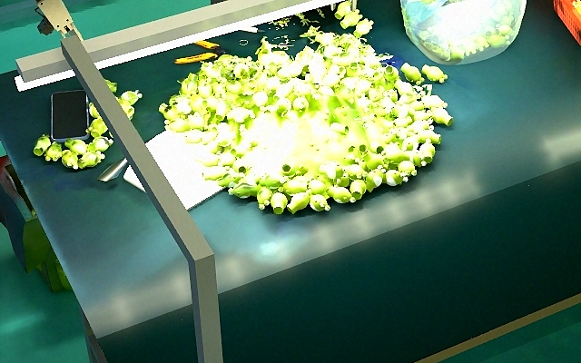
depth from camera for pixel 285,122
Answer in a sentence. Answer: Pixel 285,122 sits 236 centimeters from the camera.
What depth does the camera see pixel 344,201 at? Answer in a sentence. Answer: The z-distance from the camera to pixel 344,201 is 227 centimeters.
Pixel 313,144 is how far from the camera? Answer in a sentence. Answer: The depth at pixel 313,144 is 233 centimeters.
